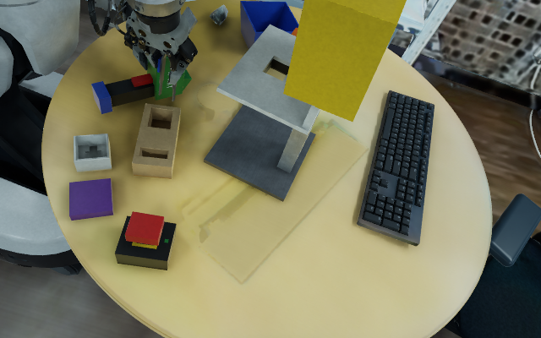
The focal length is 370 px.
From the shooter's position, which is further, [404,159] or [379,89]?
[379,89]

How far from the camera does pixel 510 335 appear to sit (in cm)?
100.5

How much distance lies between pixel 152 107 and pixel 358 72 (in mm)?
452

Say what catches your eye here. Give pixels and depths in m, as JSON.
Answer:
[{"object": "holder", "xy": [160, 122], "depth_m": 0.779}, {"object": "cap", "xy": [100, 198], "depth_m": 0.641}, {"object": "blue rectangular block", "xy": [101, 95], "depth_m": 0.703}, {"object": "stand", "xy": [325, 36], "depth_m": 0.447}, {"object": "black keyboard", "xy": [401, 137], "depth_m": 0.895}, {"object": "red rectangular block", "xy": [145, 229], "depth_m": 0.555}]

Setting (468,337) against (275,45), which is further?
(468,337)

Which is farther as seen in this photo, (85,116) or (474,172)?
(474,172)

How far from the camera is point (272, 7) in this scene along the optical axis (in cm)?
100.3

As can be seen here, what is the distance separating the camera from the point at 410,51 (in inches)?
67.21

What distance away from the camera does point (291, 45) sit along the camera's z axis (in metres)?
0.684

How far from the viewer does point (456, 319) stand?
1041 millimetres

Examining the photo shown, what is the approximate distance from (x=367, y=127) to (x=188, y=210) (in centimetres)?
49.2

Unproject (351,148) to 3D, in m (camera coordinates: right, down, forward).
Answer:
(0.188, -0.048, 0.870)

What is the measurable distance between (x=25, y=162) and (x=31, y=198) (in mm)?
158

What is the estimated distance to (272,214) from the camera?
0.722 metres

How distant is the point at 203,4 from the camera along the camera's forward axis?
1059 mm

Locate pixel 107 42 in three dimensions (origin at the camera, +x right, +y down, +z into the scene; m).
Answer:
(-0.387, -0.300, 0.886)

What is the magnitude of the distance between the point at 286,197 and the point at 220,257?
0.186 meters

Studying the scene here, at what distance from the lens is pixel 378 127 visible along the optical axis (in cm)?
93.2
